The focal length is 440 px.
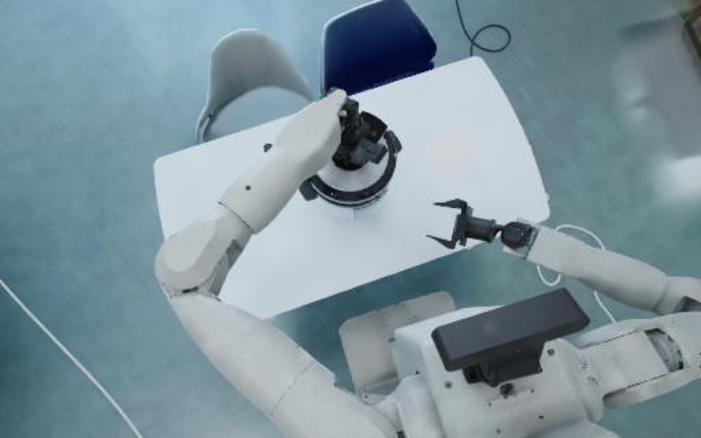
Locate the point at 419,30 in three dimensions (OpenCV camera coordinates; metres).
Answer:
(0.264, -0.718, 1.673)

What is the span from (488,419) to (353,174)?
0.697 m

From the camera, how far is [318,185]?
114.4 centimetres

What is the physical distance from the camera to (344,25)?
5.354 ft

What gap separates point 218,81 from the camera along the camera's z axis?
167.6 centimetres

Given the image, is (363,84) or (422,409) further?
(363,84)

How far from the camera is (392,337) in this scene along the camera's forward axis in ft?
5.980

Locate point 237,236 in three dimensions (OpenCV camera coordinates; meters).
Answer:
(-0.203, 0.031, 0.789)

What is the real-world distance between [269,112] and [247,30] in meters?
0.383

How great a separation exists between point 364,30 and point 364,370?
135.1 cm

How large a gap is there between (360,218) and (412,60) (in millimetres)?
844

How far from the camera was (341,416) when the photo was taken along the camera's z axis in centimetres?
64.9

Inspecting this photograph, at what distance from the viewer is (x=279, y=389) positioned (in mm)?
666

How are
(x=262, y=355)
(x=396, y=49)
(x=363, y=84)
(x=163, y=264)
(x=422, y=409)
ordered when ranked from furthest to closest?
(x=363, y=84) > (x=396, y=49) > (x=163, y=264) > (x=262, y=355) > (x=422, y=409)

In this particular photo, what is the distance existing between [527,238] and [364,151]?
1.466 ft

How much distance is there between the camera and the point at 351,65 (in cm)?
184.4

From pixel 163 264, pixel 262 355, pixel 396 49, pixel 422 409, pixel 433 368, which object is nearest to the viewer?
pixel 433 368

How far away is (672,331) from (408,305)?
1.172m

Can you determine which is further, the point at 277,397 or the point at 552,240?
the point at 552,240

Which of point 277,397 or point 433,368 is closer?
point 433,368

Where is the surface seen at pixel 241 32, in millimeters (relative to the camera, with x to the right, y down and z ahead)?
(-369, -633, 1486)

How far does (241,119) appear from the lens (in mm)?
1806

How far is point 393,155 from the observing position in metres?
1.160
